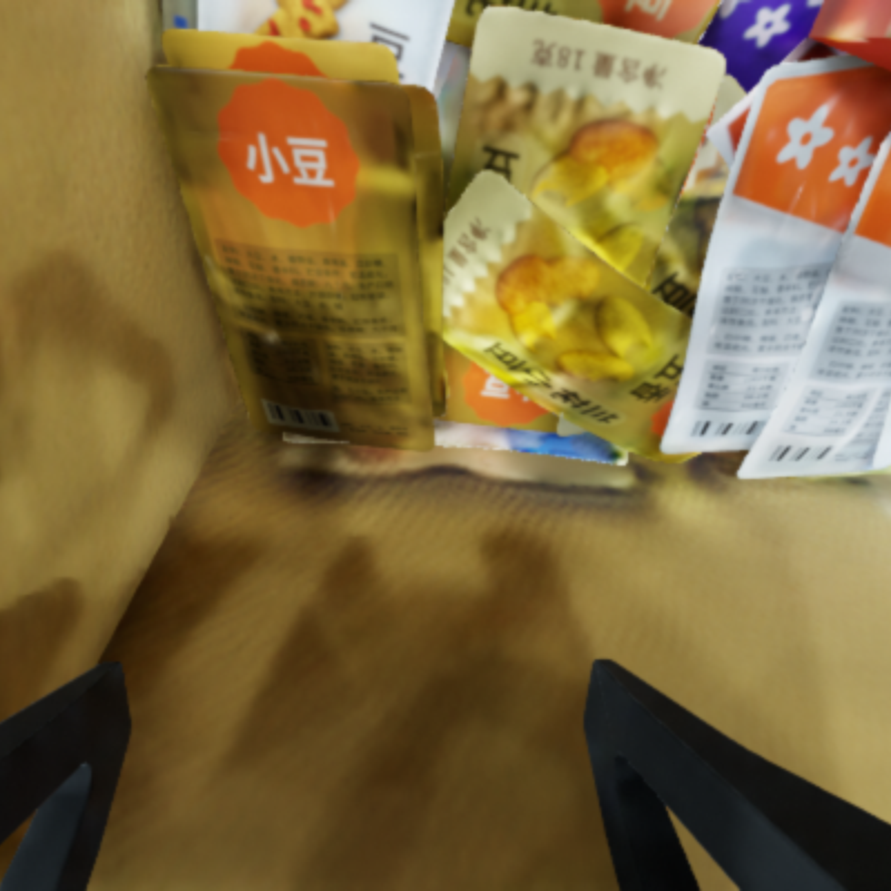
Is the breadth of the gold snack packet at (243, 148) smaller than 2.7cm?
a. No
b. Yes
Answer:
a
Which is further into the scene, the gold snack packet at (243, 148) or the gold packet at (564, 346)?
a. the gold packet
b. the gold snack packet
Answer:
a
